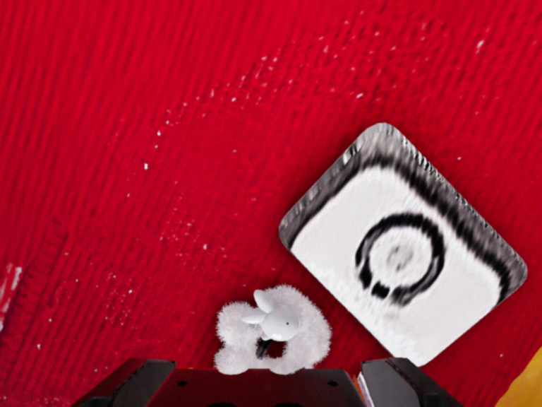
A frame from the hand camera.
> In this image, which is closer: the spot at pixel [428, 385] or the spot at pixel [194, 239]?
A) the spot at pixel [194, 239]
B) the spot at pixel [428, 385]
B
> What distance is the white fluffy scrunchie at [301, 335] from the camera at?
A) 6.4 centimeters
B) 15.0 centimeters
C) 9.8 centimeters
B
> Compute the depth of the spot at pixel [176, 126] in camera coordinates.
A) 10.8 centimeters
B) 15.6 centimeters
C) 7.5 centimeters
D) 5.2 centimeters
B
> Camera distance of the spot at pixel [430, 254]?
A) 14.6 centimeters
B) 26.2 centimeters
A
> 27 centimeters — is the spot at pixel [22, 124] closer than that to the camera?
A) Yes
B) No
A
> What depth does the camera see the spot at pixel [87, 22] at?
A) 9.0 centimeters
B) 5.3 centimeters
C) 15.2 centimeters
C
